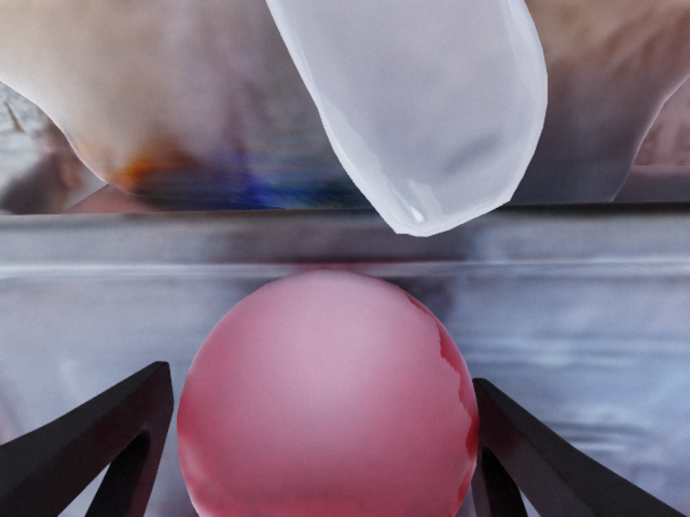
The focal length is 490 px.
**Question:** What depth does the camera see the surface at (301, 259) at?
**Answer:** Estimated at 0.096 m.

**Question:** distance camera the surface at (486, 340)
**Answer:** That's 0.125 m.

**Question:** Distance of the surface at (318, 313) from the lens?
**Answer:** Depth: 0.083 m.

